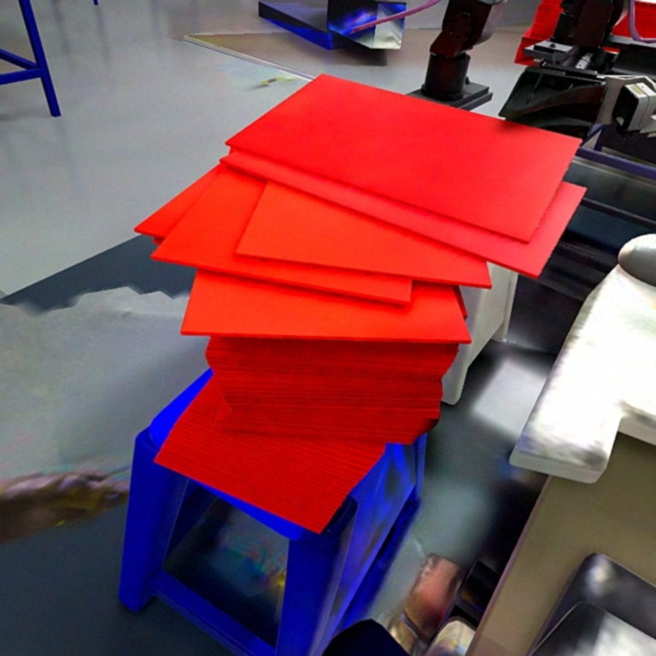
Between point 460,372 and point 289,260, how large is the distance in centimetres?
91.3

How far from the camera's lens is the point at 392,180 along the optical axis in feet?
1.80

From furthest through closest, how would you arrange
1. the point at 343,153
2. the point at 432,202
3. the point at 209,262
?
the point at 343,153 → the point at 432,202 → the point at 209,262

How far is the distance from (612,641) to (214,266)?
1.179 feet

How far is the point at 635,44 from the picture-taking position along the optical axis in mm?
632

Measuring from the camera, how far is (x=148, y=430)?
668 millimetres

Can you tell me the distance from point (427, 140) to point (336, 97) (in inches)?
6.21

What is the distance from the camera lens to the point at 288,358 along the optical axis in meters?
0.46

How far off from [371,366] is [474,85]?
0.64m

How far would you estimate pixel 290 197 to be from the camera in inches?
20.69

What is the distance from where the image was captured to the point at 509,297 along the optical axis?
1.40m

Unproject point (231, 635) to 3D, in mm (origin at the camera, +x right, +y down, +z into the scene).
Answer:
(-151, 479, 776)

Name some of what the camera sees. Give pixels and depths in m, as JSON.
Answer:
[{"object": "red board", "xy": [466, 146], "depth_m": 0.595}]

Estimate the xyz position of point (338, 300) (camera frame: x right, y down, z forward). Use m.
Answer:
(0.009, -0.023, 0.421)

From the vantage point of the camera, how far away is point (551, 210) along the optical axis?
540 mm

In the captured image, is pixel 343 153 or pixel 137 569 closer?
pixel 343 153

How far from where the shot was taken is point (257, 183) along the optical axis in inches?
21.81

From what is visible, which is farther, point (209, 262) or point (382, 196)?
point (382, 196)
